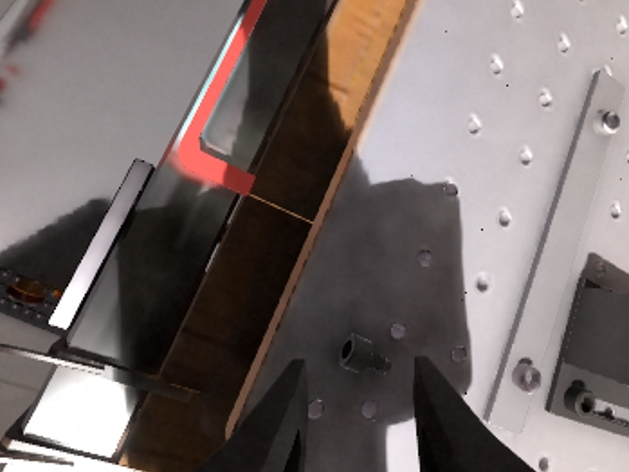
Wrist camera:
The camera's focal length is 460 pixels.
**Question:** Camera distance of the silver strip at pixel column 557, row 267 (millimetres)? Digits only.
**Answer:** 160

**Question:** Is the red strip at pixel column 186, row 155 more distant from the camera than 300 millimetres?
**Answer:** No.

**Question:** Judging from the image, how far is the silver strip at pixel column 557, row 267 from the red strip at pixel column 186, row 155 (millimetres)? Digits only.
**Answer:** 134

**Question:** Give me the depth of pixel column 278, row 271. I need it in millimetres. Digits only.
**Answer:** 153

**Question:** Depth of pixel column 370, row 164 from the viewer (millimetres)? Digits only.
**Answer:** 145

